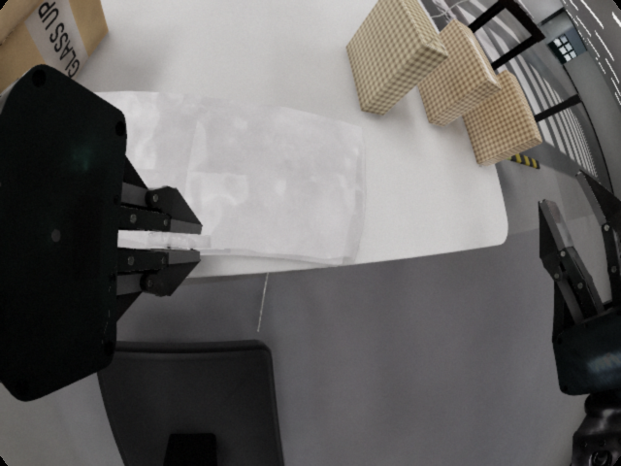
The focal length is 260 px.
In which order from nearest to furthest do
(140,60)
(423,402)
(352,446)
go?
(140,60), (352,446), (423,402)

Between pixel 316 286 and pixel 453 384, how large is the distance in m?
1.079

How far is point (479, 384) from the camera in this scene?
51.02 inches

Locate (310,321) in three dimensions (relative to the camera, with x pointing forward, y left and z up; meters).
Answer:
(0.994, 0.002, -0.349)

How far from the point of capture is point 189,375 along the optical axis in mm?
620

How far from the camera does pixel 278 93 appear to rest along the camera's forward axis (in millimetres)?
215

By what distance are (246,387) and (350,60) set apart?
2.646ft

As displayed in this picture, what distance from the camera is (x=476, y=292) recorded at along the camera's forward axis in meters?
1.367

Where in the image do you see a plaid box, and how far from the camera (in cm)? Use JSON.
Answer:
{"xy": [399, 61], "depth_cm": 17.6}

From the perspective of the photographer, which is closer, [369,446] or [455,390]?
[369,446]

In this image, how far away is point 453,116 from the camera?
25.9 cm

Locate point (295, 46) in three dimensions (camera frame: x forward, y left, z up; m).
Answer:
(0.233, 0.016, 0.201)

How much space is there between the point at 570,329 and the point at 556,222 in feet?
0.234

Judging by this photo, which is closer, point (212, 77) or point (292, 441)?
point (212, 77)

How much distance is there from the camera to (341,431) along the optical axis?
0.952 metres

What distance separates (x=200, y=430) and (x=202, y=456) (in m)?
0.129

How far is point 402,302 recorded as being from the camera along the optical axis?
1.157m

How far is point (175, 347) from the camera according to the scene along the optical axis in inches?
25.97
